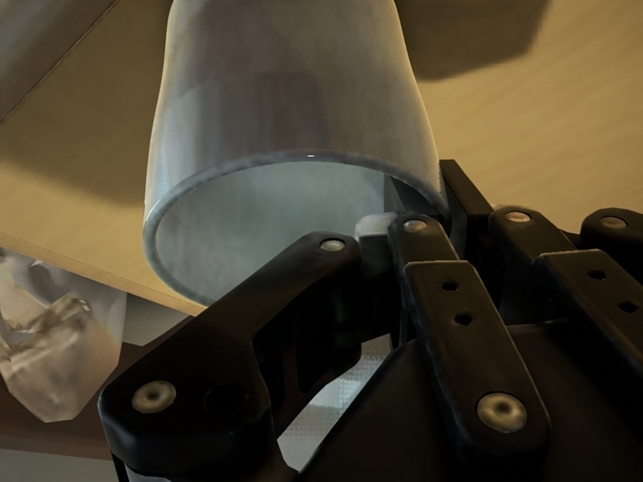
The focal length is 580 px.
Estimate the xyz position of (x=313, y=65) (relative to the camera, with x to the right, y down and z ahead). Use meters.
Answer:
(-0.002, -0.039, 0.128)

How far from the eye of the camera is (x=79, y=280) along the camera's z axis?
80.8 centimetres

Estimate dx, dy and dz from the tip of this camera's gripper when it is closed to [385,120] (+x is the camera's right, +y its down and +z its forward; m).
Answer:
(-0.013, -0.013, -0.039)

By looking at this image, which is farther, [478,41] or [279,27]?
[478,41]

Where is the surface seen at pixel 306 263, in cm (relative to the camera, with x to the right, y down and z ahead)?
(-0.3, 0.4, 10.8)

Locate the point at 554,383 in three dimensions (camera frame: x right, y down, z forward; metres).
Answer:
(0.032, 0.020, 0.081)

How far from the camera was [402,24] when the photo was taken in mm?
205

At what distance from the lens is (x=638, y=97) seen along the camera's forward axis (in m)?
0.241

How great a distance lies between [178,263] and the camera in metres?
0.158

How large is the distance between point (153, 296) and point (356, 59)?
0.277 meters

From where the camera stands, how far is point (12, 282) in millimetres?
737

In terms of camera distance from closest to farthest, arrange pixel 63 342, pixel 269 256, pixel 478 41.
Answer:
pixel 269 256 < pixel 478 41 < pixel 63 342

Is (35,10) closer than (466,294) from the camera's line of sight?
No

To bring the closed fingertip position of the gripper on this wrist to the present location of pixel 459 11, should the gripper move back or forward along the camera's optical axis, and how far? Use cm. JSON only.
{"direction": "forward", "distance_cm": 3.6}

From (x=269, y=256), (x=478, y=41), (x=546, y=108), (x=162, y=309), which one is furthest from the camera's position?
(x=162, y=309)

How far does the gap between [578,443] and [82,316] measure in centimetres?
78.4

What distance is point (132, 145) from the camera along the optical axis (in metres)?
0.251

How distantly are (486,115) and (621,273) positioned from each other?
16.6 centimetres

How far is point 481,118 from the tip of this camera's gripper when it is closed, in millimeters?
99

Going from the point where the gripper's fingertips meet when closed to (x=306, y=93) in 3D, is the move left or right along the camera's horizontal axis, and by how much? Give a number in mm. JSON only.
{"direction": "left", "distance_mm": 31}

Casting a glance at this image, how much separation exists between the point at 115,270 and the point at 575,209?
0.856ft

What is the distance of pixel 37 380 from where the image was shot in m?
0.719

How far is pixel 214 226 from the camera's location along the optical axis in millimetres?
179

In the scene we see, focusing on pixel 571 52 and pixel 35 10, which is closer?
pixel 35 10

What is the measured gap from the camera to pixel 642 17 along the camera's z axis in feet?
0.680

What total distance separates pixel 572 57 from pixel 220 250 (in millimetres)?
152

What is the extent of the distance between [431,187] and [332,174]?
0.075m
